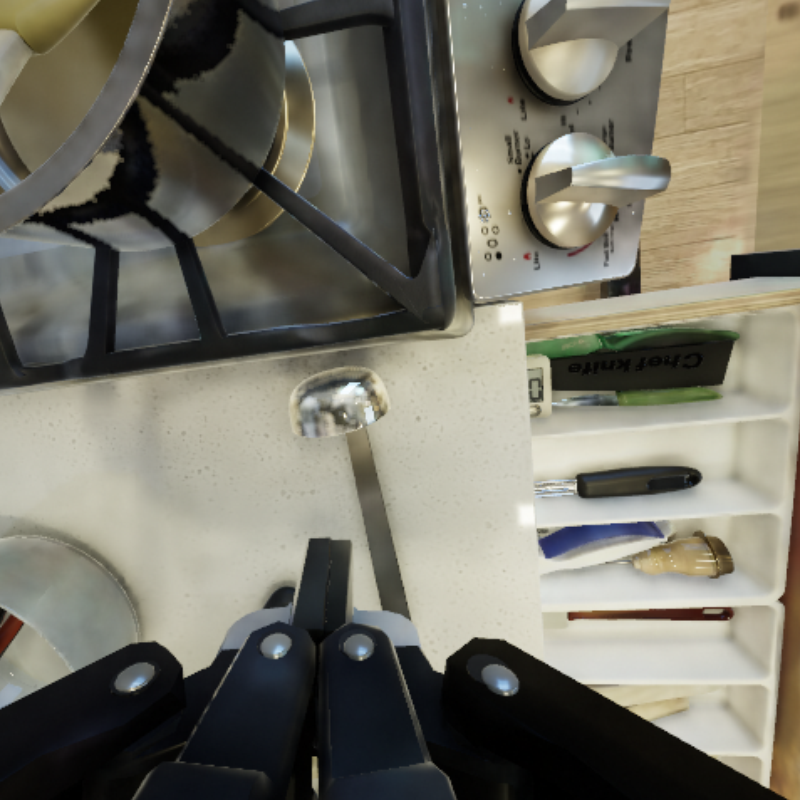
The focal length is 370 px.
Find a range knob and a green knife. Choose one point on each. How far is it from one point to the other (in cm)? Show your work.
Range knob: at (587, 180), depth ≈ 15.8 cm
Green knife: at (686, 336), depth ≈ 34.5 cm
Gap in the image plane ≈ 21.6 cm
Depth gap = 34.5 - 15.8 = 18.7 cm
Total distance = sqrt(gap in the image plane^2 + depth gap^2) = sqrt(21.6^2 + 18.7^2) = 28.6 cm
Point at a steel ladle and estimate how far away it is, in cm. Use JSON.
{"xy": [346, 401], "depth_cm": 18.5}
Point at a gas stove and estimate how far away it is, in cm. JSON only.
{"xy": [358, 4], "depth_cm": 16.0}
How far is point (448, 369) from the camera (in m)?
0.233
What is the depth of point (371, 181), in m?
0.229
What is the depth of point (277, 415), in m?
0.252
